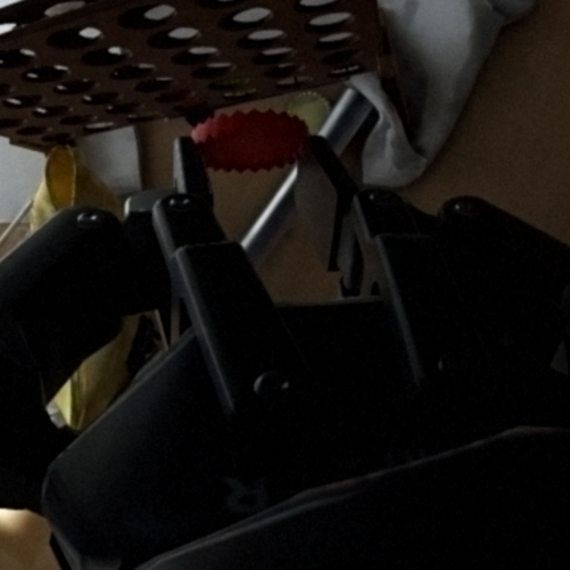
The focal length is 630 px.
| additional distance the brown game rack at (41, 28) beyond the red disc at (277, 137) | 2.4 in |
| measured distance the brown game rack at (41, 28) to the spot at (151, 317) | 10.0 in |
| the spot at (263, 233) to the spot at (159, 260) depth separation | 12.0 in |
